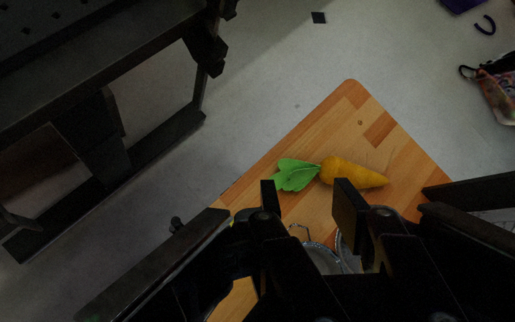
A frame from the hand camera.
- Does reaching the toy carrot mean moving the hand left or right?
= right
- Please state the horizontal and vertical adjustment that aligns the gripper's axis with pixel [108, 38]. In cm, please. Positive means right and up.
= -14.6, 8.1
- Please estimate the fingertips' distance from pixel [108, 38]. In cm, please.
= 22.4
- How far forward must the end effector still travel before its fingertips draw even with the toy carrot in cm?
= 23.5
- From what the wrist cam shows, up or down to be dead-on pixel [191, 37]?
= up
